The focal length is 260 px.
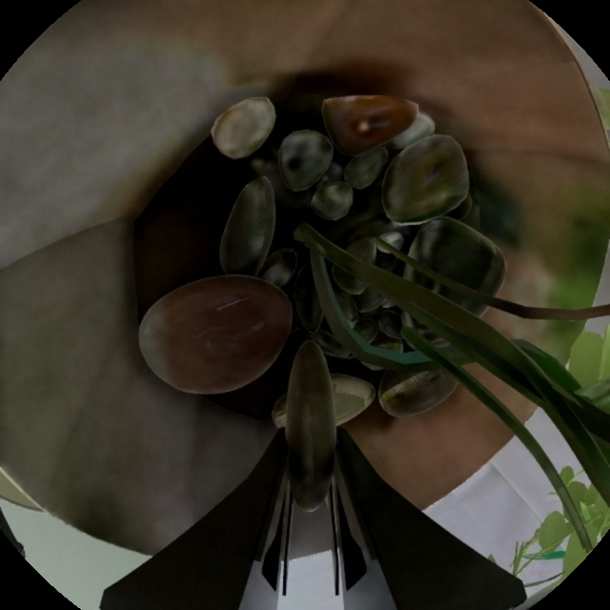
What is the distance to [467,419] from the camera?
12.3cm

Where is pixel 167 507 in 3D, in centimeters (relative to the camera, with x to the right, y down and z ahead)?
(-4.9, 7.2, 6.4)

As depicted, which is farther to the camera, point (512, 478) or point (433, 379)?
point (512, 478)

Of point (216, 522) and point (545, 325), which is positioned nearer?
point (216, 522)

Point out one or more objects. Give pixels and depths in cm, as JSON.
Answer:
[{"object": "long grey stone", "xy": [248, 253], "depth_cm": 7.7}, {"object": "cream stone", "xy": [259, 115], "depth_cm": 5.7}, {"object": "smooth pebble", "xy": [218, 353], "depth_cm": 8.4}, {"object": "olive brown pebble", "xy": [306, 430], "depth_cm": 6.9}]

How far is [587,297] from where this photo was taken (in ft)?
0.214

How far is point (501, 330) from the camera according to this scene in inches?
4.78

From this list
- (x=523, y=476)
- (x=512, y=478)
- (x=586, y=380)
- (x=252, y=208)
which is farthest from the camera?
(x=512, y=478)

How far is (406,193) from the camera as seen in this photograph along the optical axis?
0.073 meters

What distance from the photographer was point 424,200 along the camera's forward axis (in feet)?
0.237

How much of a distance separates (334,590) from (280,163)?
661 millimetres

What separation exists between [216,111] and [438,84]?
0.068 m

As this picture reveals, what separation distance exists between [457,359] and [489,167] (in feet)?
0.332

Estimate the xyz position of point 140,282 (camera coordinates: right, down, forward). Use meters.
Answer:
(-0.061, -0.008, 0.084)

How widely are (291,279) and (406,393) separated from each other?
0.089 meters

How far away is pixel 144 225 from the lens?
0.242 feet

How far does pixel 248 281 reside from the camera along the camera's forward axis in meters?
0.079

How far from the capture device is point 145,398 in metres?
0.086
